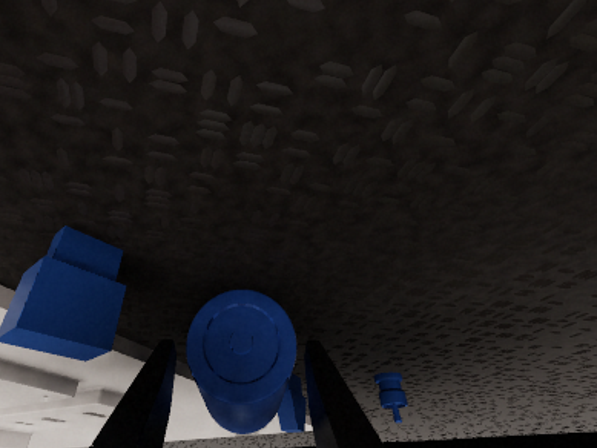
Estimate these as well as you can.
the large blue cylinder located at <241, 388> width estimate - 0.031 m
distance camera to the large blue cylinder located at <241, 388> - 0.098 m
